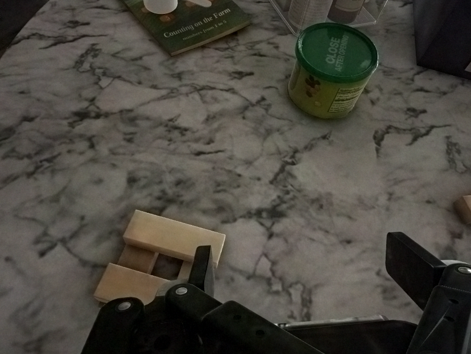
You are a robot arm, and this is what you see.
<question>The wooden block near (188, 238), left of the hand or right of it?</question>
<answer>left</answer>
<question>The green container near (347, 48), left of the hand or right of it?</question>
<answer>right</answer>
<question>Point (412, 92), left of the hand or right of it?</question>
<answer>right</answer>
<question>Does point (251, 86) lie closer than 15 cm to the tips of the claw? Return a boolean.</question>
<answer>False</answer>
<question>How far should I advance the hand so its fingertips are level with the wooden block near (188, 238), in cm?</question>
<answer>7.6</answer>
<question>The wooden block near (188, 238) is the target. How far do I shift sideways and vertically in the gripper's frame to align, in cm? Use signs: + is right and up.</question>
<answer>[-6.7, -2.9]</answer>
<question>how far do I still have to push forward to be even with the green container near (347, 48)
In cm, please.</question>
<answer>20.4</answer>
